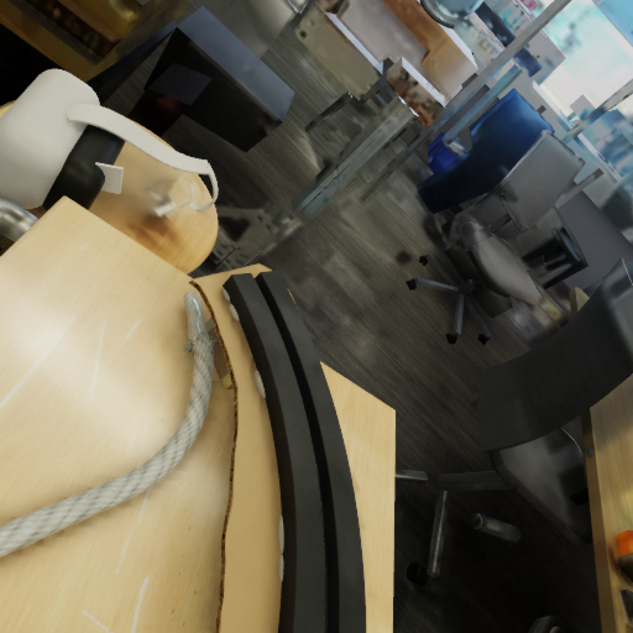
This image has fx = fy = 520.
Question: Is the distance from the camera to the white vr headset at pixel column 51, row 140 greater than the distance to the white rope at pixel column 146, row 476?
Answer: yes

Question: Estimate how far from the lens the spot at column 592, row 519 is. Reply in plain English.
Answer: It's about 1274 millimeters away.

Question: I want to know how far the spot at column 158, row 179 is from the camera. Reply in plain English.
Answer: 764 millimeters, roughly.

